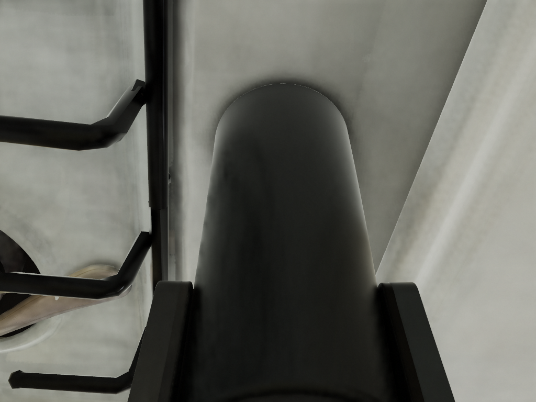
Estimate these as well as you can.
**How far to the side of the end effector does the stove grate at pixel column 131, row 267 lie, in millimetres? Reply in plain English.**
The side-to-side move that centers the gripper on the stove grate at pixel column 131, row 267 is 50mm to the left.

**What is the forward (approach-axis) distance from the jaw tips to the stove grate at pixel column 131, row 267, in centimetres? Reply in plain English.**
For the fingertips to be even with the stove grate at pixel column 131, row 267, the arm must advance 4.6cm.

